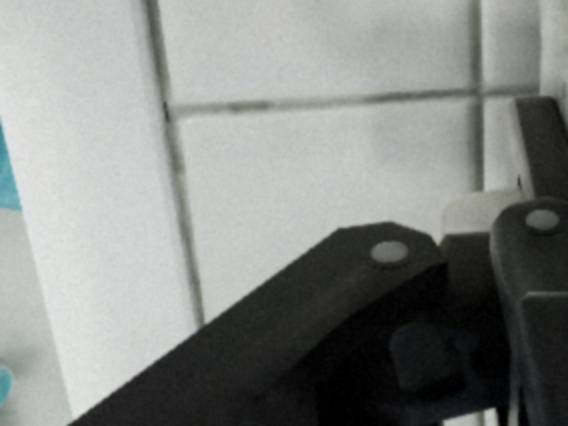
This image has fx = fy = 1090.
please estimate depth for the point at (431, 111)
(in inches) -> Somewhere near 7.8 in.
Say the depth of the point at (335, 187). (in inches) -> 8.1 in.
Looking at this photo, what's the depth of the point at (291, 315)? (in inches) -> I'd estimate 4.4 in.
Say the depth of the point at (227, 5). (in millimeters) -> It's 190 mm away.
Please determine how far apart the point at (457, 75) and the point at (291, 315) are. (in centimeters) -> Around 9.4 cm.
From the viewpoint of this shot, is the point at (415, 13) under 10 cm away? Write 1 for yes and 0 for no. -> 0
